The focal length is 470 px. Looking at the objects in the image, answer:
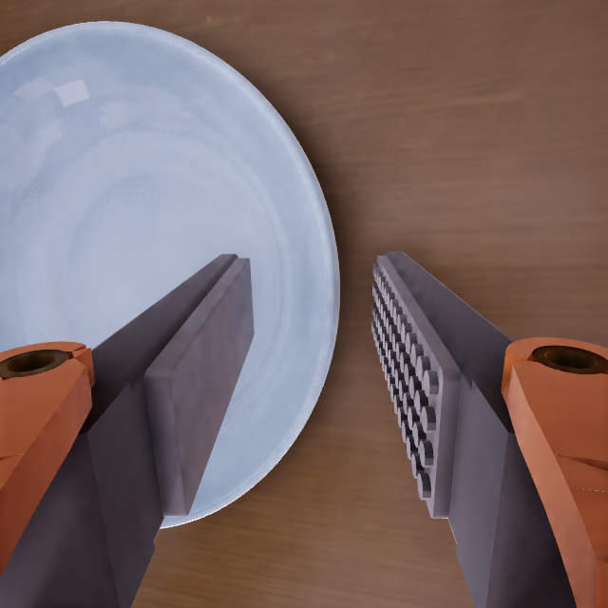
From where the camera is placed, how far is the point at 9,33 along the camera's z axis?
0.165 meters

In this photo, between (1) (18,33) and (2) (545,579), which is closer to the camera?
(2) (545,579)

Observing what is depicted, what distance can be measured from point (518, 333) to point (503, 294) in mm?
11

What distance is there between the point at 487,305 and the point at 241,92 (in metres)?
0.086

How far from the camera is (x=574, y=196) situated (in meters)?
0.119

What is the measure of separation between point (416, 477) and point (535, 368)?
2.9 centimetres

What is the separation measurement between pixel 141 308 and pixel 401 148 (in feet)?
0.318

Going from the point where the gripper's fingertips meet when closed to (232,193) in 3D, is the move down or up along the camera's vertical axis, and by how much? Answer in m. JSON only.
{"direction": "up", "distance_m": 0.032}

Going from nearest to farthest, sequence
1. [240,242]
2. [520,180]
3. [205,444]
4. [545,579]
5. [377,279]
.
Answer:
1. [545,579]
2. [205,444]
3. [377,279]
4. [520,180]
5. [240,242]

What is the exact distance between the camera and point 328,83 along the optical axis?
134mm

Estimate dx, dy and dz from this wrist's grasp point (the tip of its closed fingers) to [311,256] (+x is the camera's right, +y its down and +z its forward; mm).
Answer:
(0, -12, 16)

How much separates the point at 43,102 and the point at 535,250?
0.492 feet

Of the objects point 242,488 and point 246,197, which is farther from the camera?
point 246,197

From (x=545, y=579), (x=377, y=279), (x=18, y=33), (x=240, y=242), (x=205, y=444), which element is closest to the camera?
(x=545, y=579)

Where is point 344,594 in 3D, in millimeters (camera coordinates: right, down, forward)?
(13, 93, 149)

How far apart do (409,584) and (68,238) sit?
0.520ft

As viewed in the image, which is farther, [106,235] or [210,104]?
[106,235]

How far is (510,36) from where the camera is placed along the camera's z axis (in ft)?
0.392

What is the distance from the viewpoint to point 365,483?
0.469ft

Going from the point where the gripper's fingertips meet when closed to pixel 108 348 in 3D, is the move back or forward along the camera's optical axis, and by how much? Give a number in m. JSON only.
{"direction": "back", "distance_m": 0.056}

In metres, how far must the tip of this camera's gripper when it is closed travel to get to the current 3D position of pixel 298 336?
0.025

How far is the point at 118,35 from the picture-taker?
0.394 ft

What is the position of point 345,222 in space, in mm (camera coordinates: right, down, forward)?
(12, -24, 137)

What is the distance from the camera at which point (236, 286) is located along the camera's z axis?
93 millimetres

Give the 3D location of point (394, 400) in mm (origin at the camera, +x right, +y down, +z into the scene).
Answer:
(15, 16, 79)

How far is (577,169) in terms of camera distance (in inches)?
4.65

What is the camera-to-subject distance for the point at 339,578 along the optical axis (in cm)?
14.9
